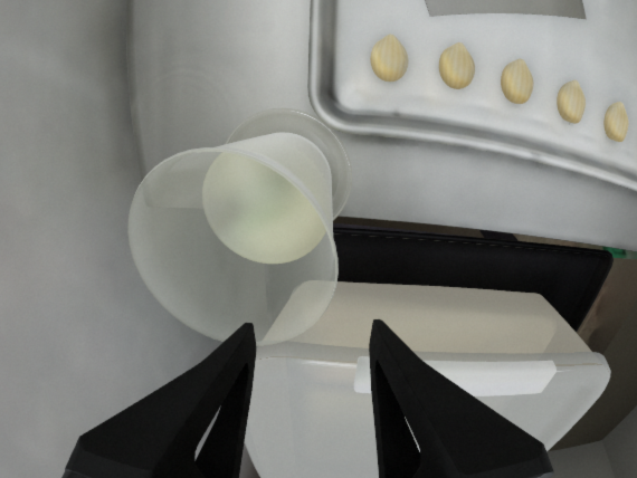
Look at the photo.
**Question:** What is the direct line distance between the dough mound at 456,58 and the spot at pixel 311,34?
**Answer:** 0.105 meters

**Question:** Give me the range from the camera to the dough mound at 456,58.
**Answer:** 0.194 meters

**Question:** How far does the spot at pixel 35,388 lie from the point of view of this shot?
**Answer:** 0.177 meters

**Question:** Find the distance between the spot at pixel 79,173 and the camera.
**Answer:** 0.236 meters

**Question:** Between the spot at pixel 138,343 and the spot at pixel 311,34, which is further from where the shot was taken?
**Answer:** the spot at pixel 138,343

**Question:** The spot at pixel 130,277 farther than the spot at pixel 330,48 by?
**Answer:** 0.120 meters

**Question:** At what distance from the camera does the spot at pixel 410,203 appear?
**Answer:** 0.269 meters

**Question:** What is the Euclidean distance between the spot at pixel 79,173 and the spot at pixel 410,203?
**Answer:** 0.305 meters

